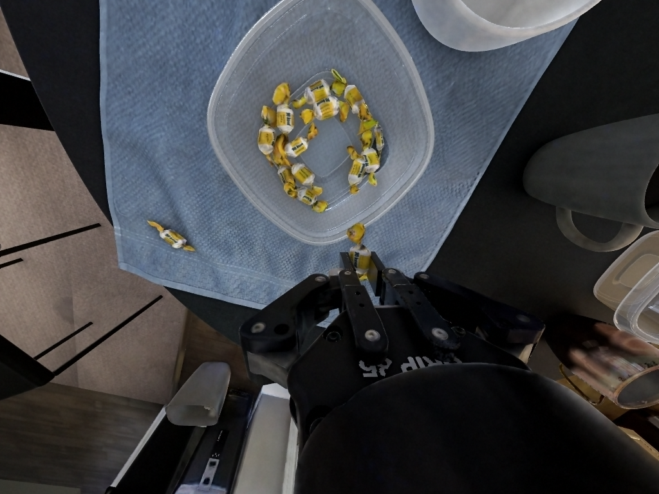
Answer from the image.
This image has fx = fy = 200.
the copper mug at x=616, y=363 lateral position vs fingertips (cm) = 34.8 right
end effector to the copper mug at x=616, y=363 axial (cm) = 1.8
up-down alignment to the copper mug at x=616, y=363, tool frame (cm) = 15.7 down
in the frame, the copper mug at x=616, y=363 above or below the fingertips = below
